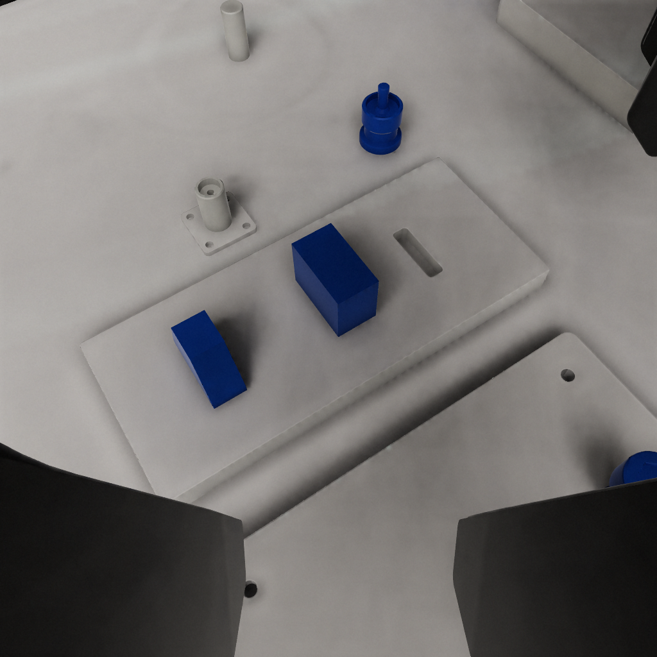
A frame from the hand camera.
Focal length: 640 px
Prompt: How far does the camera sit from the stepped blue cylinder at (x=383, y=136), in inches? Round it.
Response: About 8 in.

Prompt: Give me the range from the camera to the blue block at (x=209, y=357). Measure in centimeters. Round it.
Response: About 14 cm.

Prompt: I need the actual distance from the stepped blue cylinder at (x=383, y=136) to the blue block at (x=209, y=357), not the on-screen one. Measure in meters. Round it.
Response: About 0.10 m.

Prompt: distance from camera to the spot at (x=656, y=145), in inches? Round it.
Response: About 6 in.

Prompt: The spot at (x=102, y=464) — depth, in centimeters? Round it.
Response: About 16 cm.

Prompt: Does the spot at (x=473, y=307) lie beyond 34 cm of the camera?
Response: Nope.

